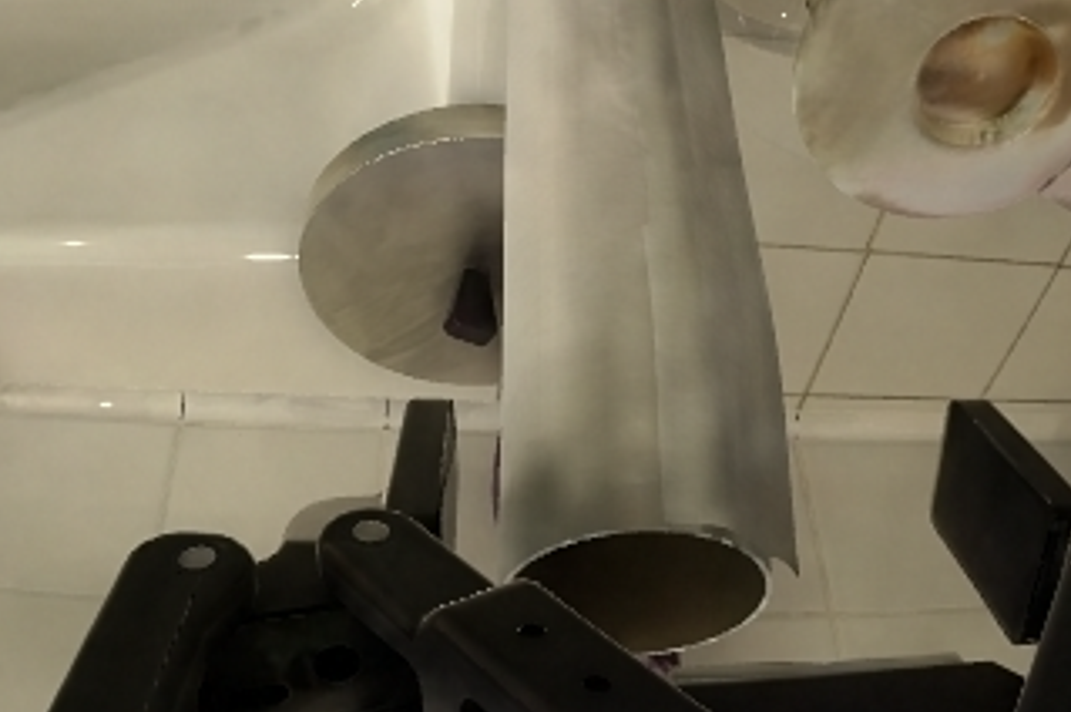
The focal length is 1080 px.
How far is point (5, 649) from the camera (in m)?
0.468
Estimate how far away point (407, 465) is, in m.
0.136
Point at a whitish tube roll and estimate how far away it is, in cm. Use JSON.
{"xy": [626, 226], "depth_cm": 19.1}
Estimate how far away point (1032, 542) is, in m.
0.129
